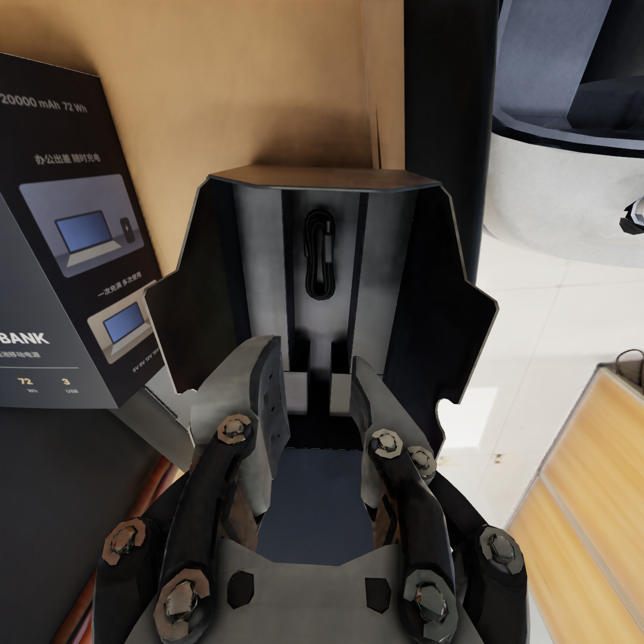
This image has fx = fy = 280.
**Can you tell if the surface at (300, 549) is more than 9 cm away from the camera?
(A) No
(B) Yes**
B

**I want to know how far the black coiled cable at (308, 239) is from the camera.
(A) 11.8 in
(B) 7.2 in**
B

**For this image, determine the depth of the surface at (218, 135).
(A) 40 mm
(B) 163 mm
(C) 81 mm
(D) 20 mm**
B

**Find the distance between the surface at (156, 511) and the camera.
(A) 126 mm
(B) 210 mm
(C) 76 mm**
C

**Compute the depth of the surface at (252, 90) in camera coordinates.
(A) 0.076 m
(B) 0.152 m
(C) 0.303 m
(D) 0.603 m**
B

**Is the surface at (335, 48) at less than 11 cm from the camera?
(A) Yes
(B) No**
B

